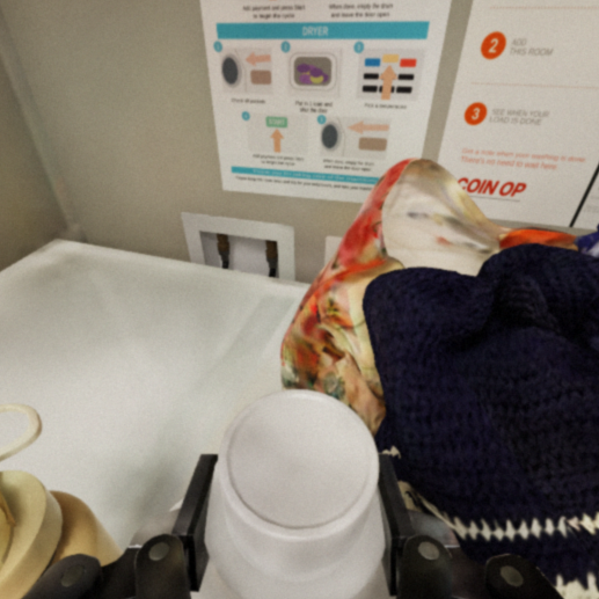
the point at (593, 510) depth estimate: 9.1 inches
distance from the point at (569, 338) to the point at (68, 155): 39.9 inches
depth reading for the point at (264, 481): 4.1 inches
Euclidean distance the point at (502, 274) to the point at (593, 510): 6.1 inches
greater camera distance (the point at (68, 155), the point at (569, 338)): the point at (68, 155)
depth of the point at (393, 248): 22.2 inches
